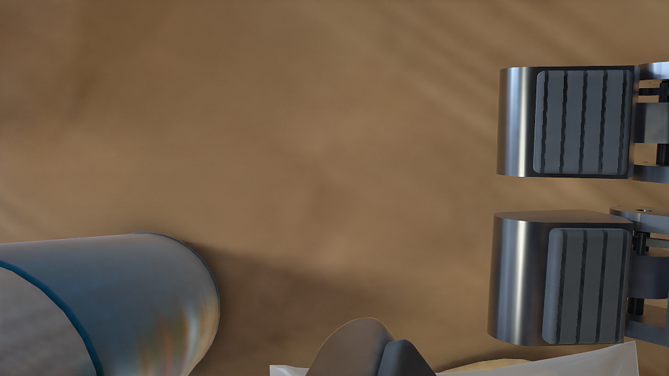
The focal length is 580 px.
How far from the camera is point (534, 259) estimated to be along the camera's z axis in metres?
0.10

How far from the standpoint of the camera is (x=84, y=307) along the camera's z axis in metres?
0.09

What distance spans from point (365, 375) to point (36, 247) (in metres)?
0.06

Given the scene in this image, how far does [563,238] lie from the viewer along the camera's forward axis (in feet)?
0.33

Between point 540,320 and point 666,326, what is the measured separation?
0.086 ft

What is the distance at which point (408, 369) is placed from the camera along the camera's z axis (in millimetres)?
84

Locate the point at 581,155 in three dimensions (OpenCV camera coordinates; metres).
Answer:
(0.050, -0.007, 0.117)

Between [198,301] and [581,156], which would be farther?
[198,301]

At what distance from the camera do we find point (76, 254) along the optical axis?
0.339 feet

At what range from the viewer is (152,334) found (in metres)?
0.10

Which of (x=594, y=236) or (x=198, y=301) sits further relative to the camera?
(x=198, y=301)

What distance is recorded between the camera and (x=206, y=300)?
0.16 meters

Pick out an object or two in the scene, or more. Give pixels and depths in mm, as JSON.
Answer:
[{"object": "blue grey can", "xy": [167, 299], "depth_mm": 122}]

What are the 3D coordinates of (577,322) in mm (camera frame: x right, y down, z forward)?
(43, 24, 104)

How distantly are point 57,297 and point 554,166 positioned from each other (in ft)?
0.30

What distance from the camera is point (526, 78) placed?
0.12 meters

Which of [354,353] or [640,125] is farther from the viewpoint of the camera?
[640,125]
